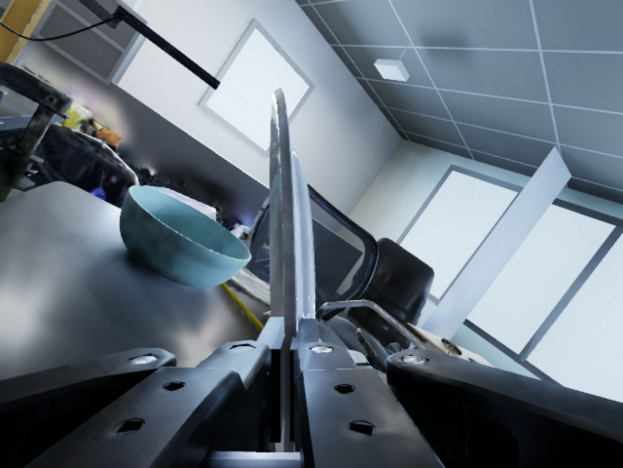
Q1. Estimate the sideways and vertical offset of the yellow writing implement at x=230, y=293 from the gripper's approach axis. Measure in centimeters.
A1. The sideways and vertical offset from the gripper's axis to the yellow writing implement at x=230, y=293 is 10.9 cm to the left and 3.7 cm down.

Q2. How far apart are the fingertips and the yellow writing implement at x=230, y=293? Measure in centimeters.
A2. The gap is 37.3 cm.

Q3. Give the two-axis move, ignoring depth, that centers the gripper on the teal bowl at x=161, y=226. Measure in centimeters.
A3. 15.1 cm to the left and 5.2 cm up to line up with the teal bowl at x=161, y=226.

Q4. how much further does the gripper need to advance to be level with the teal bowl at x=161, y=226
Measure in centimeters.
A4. Around 23.1 cm to go.

